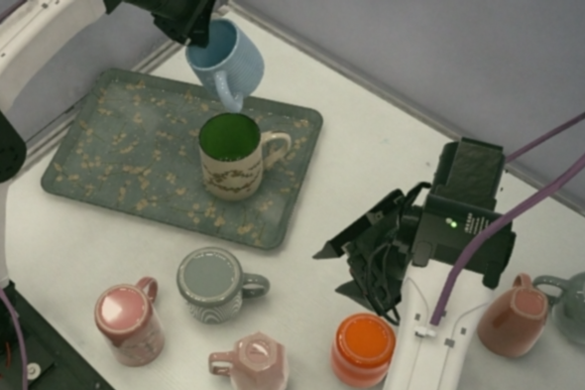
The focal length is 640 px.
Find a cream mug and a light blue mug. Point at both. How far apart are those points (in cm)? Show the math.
Cream mug: at (225, 178), depth: about 104.0 cm
Light blue mug: at (218, 68), depth: about 92.8 cm
Difference in the image plane: about 14.7 cm
Depth difference = 104.0 - 92.8 = 11.2 cm
Distance = sqrt(difference in the image plane^2 + depth difference^2) = sqrt(14.7^2 + 11.2^2) = 18.5 cm
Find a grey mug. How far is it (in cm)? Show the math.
Pixel: (202, 293)
Edge pixels: (197, 250), (238, 310)
Size in pixels = sqrt((238 - 197)^2 + (310 - 250)^2) = 73 px
True size: about 11.6 cm
Depth = focal length * true size / size in pixels = 640 * 11.6 / 73 = 101.7 cm
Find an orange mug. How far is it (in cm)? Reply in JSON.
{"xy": [350, 351], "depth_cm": 86.5}
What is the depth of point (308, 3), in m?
1.209
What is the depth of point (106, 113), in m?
1.228
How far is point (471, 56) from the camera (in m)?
1.016
